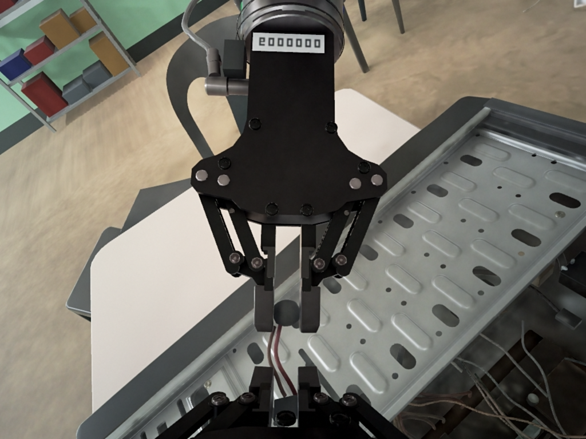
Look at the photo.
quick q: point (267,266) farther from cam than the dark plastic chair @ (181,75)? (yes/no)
no

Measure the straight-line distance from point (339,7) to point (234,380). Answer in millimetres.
241 millimetres

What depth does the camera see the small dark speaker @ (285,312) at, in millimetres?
167 millimetres

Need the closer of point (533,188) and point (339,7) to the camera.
point (339,7)

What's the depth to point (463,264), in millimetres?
246 millimetres

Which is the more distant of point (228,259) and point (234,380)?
point (234,380)

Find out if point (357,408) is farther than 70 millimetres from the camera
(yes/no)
yes

